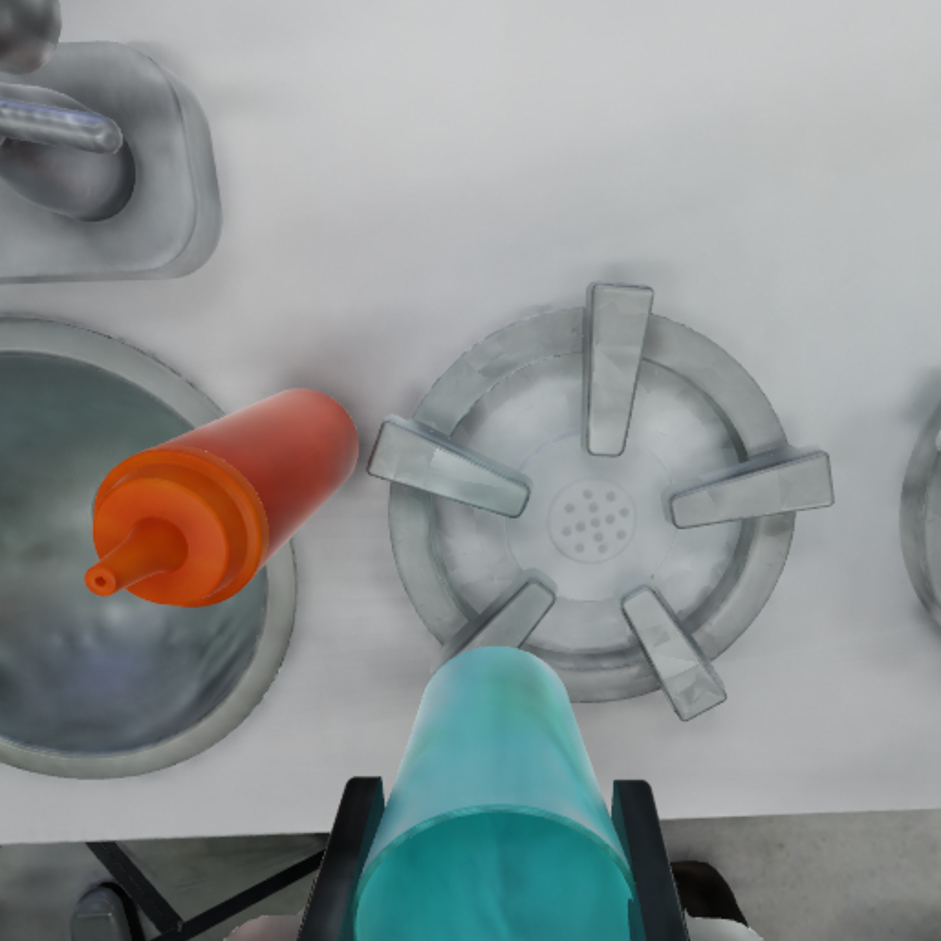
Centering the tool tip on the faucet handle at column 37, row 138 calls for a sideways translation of 9.7 cm to the left.
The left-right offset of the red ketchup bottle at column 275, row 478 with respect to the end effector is 5.1 cm to the left.
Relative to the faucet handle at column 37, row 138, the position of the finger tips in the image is lower.
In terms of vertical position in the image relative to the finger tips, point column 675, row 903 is further down.
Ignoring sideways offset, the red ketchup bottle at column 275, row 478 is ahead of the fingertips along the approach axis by 4.2 cm.
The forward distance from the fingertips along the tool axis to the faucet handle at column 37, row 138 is 6.3 cm.
